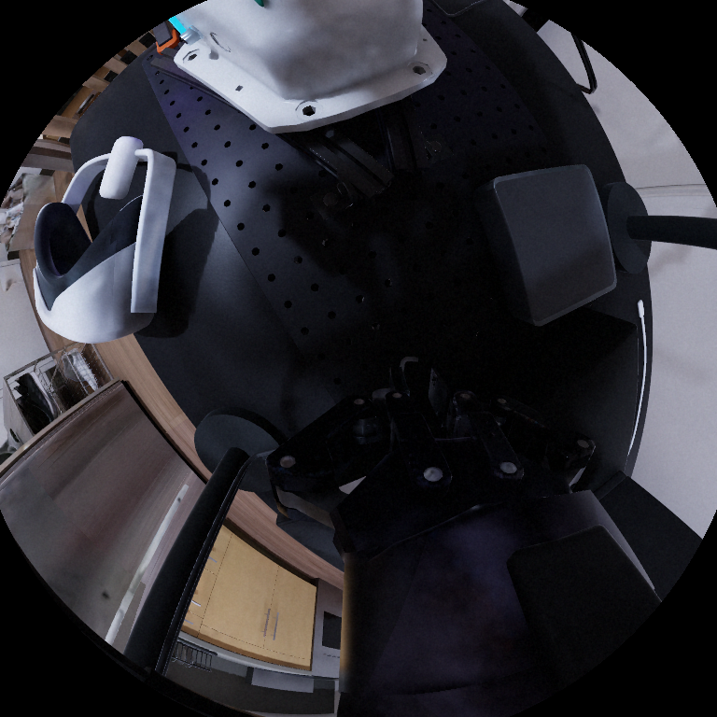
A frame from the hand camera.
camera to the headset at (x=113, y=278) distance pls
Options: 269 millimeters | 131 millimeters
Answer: 131 millimeters
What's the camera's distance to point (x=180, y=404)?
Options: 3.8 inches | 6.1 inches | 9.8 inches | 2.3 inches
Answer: 9.8 inches
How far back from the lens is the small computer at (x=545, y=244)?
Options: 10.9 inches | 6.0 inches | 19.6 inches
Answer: 6.0 inches
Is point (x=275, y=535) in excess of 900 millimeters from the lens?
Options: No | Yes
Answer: Yes
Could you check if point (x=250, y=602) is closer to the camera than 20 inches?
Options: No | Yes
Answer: No
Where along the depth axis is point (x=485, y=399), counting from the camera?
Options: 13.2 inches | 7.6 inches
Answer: 7.6 inches
